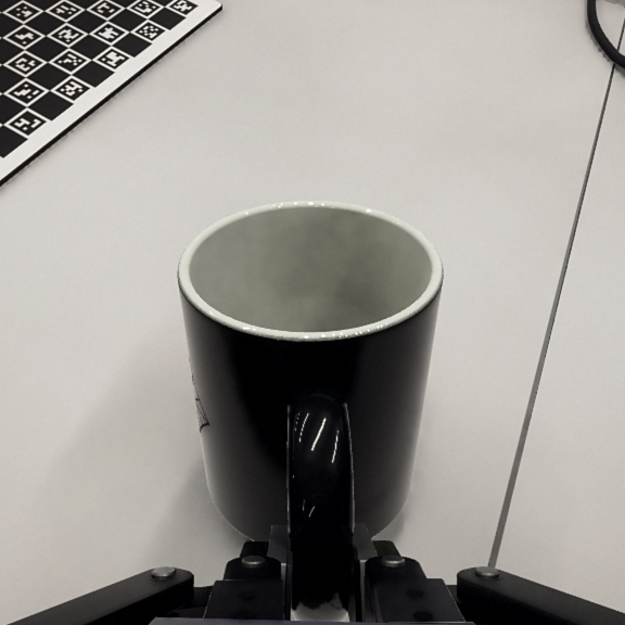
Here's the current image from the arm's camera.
As the crow flies, the spot at column 116, row 402 to the cup at column 343, row 326 is 0.109 meters.
As the crow flies, the spot at column 451, row 270 to the spot at column 357, row 318 is 0.100 meters.
A string stretched from the spot at column 208, row 353 to the spot at column 168, row 313 would measure 0.134 meters.
Straight-line distance, the spot at column 169, row 283 to the spot at column 293, row 404: 0.177 meters.
Weighing the spot at column 208, row 353 against the spot at column 169, row 283 for camera distance, the nearer is the spot at column 208, row 353.
